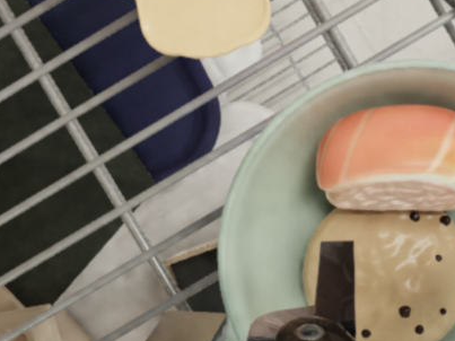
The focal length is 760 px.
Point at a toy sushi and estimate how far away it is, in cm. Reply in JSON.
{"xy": [378, 157], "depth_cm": 24.2}
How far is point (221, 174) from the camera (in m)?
0.708
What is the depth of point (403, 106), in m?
0.253
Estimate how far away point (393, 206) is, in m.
0.261
